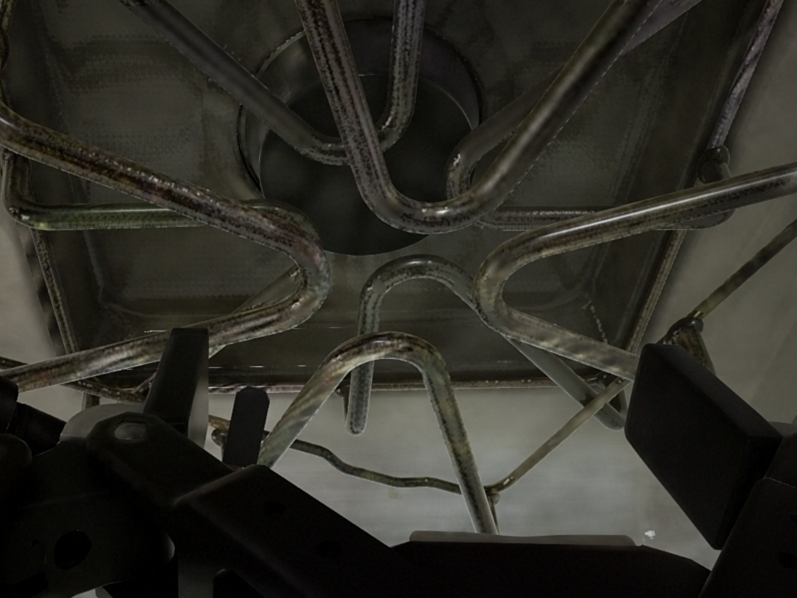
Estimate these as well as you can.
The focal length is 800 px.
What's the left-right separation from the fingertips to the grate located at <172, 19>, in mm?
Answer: Approximately 52 mm to the left.
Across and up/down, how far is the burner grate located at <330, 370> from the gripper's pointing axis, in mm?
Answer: Move the gripper 15 mm to the left and 21 mm down.
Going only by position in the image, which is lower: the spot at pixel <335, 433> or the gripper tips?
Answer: The spot at pixel <335, 433> is lower in the image.
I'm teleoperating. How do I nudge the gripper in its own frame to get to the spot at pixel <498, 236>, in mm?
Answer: Measured from the fingertips in the gripper frame, the spot at pixel <498, 236> lies 54 mm to the right, 13 mm down and 129 mm forward.
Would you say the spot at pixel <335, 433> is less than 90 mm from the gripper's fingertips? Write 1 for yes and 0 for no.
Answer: 0
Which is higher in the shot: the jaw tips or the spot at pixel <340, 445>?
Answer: The jaw tips are higher in the shot.
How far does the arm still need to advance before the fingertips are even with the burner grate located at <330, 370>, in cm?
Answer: I'd say 3.5 cm.
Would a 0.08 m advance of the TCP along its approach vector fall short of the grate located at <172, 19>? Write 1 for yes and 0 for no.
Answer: 0
